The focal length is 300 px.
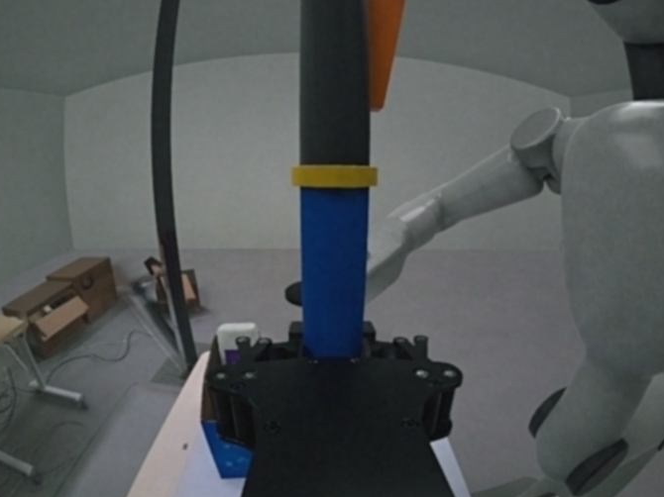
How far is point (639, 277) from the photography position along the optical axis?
16.4 cm

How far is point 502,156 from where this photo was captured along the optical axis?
0.436 metres

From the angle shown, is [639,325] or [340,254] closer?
[340,254]

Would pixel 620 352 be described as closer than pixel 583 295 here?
Yes

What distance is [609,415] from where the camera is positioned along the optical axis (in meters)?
0.209

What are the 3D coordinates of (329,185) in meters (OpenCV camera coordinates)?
(-0.001, -0.023, 0.111)

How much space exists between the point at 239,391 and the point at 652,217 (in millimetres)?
308

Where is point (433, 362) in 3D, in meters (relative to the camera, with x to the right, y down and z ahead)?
(0.039, 0.043, 0.105)

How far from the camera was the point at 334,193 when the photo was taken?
11.5 cm

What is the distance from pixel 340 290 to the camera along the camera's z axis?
0.126 m

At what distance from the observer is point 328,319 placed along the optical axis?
13.0 centimetres

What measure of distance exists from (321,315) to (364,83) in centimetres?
9.9

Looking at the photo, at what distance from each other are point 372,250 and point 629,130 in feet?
1.212

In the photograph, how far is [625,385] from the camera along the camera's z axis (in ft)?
0.647

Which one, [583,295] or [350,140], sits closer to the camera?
[350,140]

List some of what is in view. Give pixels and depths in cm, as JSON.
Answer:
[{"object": "handle", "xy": [336, 243], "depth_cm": 12.1}]

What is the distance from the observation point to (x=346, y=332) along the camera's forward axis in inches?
5.19

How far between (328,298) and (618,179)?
28.1cm
